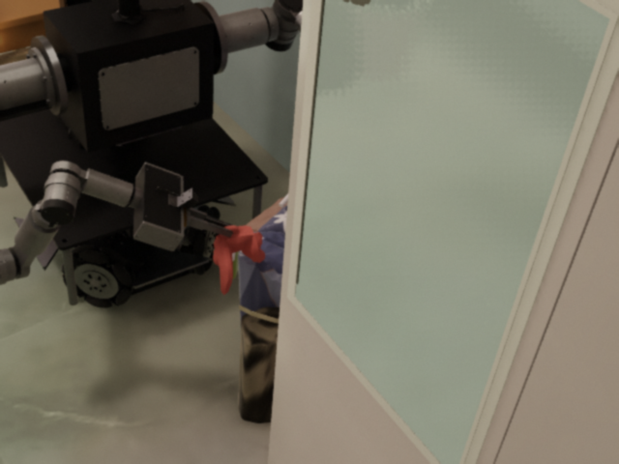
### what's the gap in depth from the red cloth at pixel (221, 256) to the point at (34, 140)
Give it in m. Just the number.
0.41

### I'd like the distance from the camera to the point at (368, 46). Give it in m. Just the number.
0.94

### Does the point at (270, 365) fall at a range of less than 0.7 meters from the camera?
no

